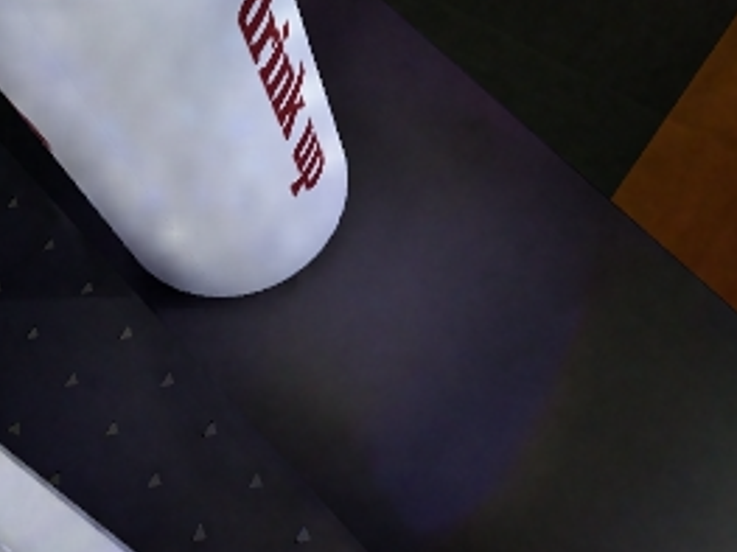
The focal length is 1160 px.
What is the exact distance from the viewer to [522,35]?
4.869 ft

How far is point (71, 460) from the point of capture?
0.418 meters

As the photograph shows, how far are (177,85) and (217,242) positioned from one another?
94 mm

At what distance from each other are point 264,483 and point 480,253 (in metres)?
0.116

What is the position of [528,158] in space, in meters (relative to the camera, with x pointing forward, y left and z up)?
(0.452, -0.063, 0.046)

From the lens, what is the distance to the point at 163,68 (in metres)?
0.301

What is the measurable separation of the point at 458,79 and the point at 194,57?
0.609 feet

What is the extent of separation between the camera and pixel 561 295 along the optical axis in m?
0.429

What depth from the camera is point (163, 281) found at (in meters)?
0.444

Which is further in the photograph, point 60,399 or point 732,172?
point 732,172

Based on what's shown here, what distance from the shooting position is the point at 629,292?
0.426 metres

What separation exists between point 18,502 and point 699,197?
3.711ft

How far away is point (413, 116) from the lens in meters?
0.466

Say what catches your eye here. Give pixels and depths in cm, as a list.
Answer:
- white water bottle [138,99]: 30.9 cm

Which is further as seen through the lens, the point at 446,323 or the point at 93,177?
the point at 446,323

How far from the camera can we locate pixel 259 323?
0.441 meters

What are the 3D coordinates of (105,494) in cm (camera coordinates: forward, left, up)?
(41.1, 9.1, -7.5)

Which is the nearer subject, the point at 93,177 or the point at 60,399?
the point at 93,177
